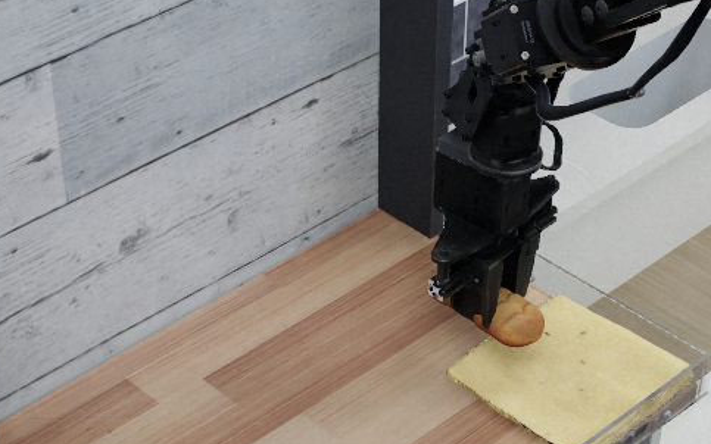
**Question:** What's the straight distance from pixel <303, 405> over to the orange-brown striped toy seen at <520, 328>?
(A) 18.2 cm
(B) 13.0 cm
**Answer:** (B)

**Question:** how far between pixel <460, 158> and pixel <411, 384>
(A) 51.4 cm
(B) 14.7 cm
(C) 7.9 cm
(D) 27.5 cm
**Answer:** (B)

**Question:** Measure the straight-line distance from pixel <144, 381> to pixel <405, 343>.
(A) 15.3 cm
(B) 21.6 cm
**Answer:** (A)

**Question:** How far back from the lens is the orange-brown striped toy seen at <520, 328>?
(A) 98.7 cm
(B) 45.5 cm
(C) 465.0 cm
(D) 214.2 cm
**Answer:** (A)

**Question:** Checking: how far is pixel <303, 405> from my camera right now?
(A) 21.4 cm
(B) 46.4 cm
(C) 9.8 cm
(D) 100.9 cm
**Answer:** (D)

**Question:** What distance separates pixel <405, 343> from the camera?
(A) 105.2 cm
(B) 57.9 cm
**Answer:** (A)

